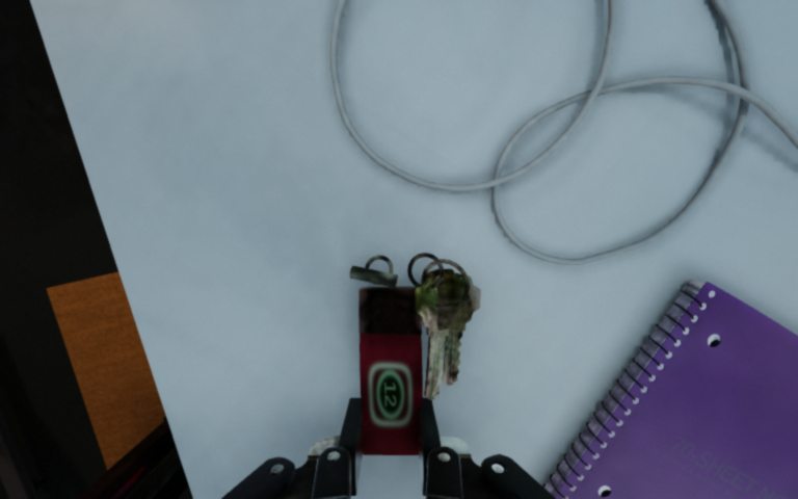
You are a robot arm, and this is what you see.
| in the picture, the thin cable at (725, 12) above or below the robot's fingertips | above |
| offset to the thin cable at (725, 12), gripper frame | right: 0.18 m / up: 0.21 m / forward: 0.03 m |
